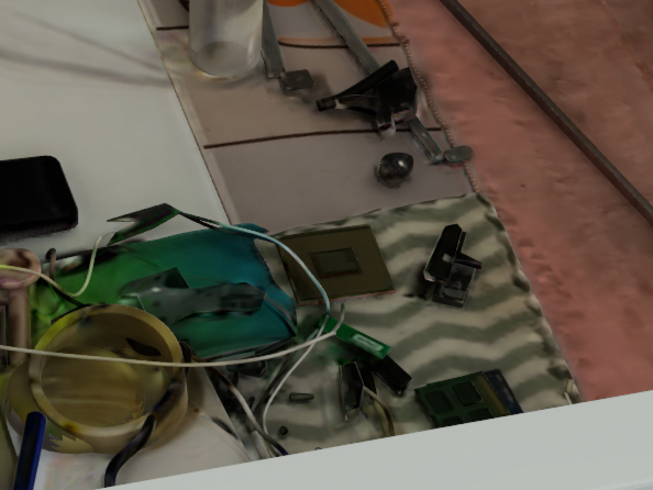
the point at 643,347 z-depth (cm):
122
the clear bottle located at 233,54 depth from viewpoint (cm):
133
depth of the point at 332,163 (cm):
130
